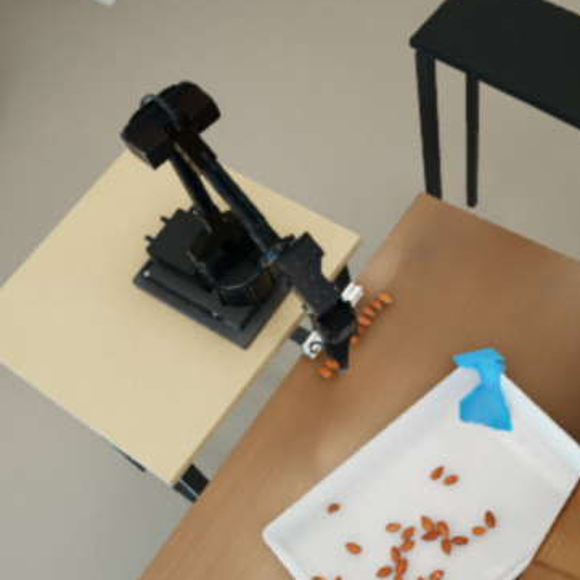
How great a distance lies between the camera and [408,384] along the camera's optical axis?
112.9 centimetres

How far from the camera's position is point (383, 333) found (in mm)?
1176

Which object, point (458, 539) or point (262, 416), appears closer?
point (458, 539)

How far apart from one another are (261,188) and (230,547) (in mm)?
601

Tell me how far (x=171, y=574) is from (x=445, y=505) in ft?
1.209

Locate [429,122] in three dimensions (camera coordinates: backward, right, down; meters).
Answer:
(-1.638, 0.270, -0.319)

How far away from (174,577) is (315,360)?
0.353 m

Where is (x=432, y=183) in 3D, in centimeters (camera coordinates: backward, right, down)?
(-180.0, 30.5, -22.4)

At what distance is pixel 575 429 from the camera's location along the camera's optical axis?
1.052m

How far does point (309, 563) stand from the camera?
102.9 cm

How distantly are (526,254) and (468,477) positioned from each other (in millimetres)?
345

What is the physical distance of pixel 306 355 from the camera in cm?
118.2

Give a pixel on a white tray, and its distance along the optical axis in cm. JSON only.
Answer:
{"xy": [508, 444], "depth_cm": 105.8}

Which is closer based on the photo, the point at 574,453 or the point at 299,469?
the point at 574,453

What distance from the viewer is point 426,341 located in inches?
45.55

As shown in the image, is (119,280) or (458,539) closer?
(458,539)

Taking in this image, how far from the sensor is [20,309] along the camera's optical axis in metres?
1.367

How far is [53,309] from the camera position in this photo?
1.353 m
